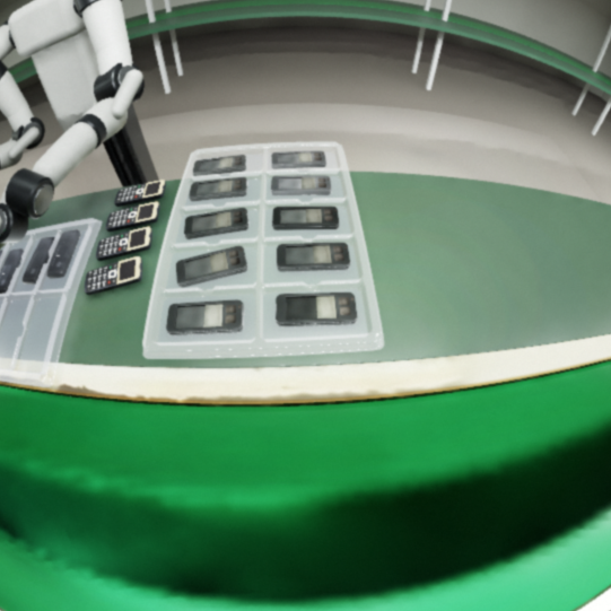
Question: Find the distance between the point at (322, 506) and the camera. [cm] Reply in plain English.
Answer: In this image, the depth of the point at (322, 506) is roughly 33.3 centimeters.

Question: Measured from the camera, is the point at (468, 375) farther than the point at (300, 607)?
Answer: yes

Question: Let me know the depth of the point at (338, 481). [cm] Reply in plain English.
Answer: The point at (338, 481) is at a depth of 34.8 centimeters.

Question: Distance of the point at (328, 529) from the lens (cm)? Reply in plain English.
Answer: The camera depth at the point at (328, 529) is 31.9 centimeters.

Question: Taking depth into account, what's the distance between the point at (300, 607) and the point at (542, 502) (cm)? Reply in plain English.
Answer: The estimated distance from the point at (542, 502) to the point at (300, 607) is 34.9 centimeters.

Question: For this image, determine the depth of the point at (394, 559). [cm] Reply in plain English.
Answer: The depth of the point at (394, 559) is 29.7 centimeters.

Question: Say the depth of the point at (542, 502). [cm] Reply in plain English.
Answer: Seen from the camera, the point at (542, 502) lies at a depth of 31.3 centimeters.

